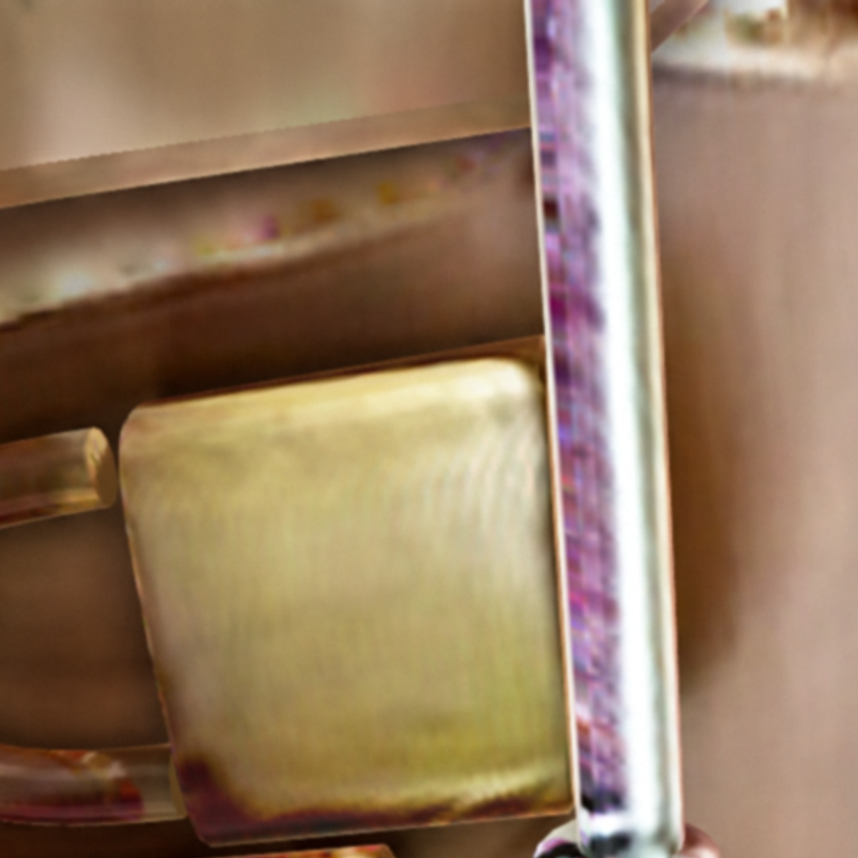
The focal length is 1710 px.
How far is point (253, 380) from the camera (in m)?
0.13
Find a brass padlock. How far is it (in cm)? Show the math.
Location: (363, 606)
Edge pixels: (170, 397), (212, 846)
Span in pixels = √((212 - 170)² + (846 - 397)²) = 451 px
Actual span ≈ 3.4 cm
Depth = focal length × actual span / span in pixels = 1710 × 3.4 / 451 = 12.9 cm
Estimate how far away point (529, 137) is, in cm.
12.3
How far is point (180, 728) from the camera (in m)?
0.13
